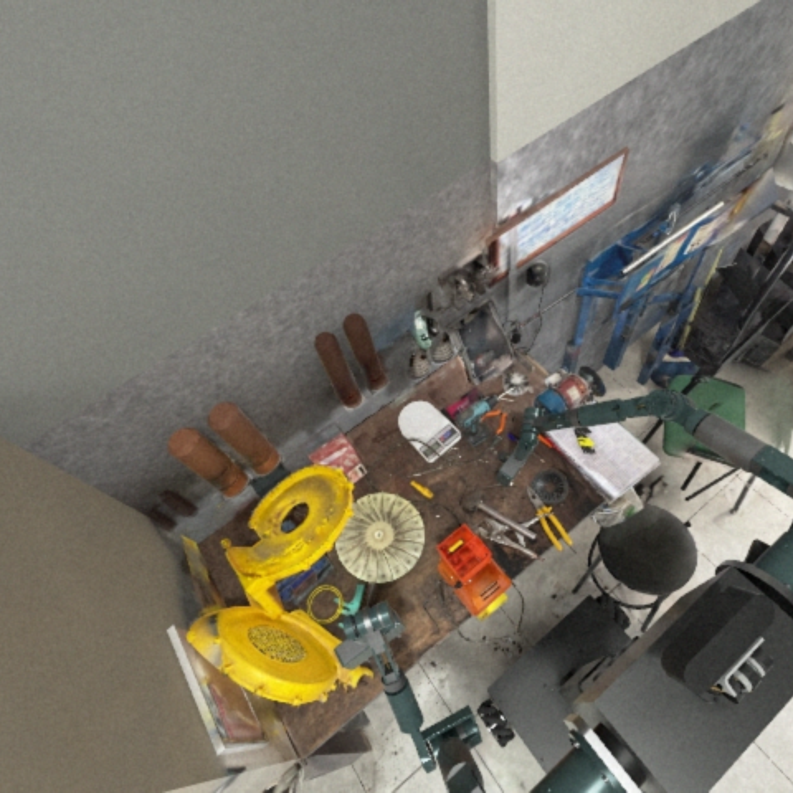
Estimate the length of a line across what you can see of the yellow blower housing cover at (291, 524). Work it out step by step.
Real size: about 40.5 cm
Edges: (243, 589), (334, 467)
Size in pixels = sqrt((334 - 243)^2 + (589 - 467)^2) = 152 px
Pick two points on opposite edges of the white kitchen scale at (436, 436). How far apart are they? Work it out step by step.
Real size: about 20.6 cm
Edges: (404, 407), (447, 449)
Size in pixels = sqrt((447 - 404)^2 + (449 - 407)^2) = 60 px
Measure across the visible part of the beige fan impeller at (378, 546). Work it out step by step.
Real size: about 26.4 cm
Edges: (364, 579), (400, 497)
Size in pixels = sqrt((400 - 364)^2 + (579 - 497)^2) = 90 px
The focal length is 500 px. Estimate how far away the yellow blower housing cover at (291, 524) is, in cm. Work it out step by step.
Depth = focal length * real size / size in pixels = 500 * 40.5 / 152 = 133.2 cm
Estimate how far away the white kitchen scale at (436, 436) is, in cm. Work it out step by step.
Depth = focal length * real size / size in pixels = 500 * 20.6 / 60 = 171.7 cm
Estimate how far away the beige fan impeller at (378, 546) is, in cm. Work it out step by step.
Depth = focal length * real size / size in pixels = 500 * 26.4 / 90 = 146.7 cm
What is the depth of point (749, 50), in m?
1.654
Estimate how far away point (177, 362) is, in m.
1.098
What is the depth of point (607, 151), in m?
1.529
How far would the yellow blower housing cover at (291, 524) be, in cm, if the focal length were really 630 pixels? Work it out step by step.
Depth = focal length * real size / size in pixels = 630 * 40.5 / 152 = 167.9 cm
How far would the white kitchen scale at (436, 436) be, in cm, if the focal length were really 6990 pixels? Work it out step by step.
Depth = focal length * real size / size in pixels = 6990 * 20.6 / 60 = 2399.9 cm
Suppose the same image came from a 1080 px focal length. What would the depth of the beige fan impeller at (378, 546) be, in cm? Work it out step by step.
Depth = focal length * real size / size in pixels = 1080 * 26.4 / 90 = 316.8 cm
